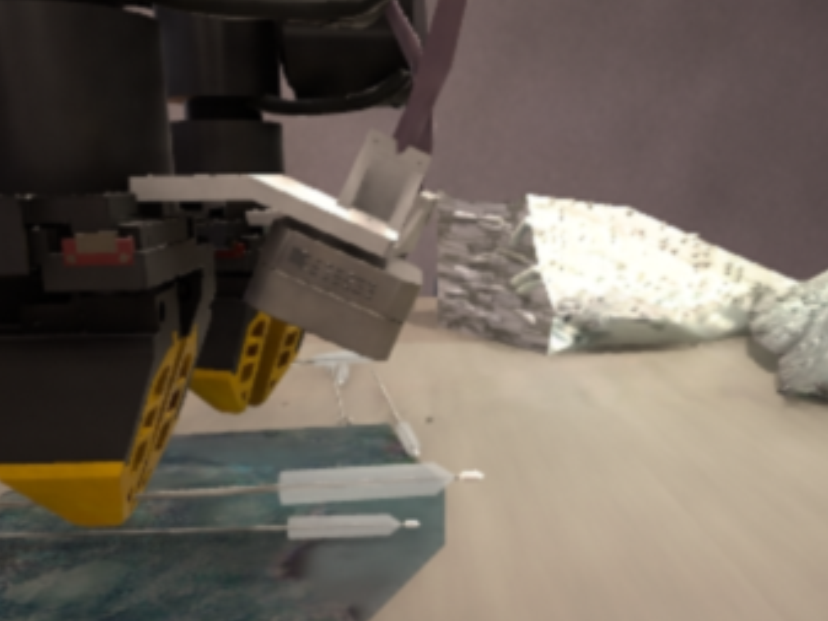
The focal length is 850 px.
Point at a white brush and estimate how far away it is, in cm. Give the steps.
Location: (367, 477)
Edges: (135, 497), (483, 474)
Size in the image = sqrt((483 - 135)**2 + (497 - 474)**2) = 349 px
Physical size ~ 10.6 cm
Depth = focal length * physical size / size in the image = 850 * 10.6 / 349 = 25.8 cm
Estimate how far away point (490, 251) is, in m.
0.92
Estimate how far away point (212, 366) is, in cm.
40.5
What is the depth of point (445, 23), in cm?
22.1
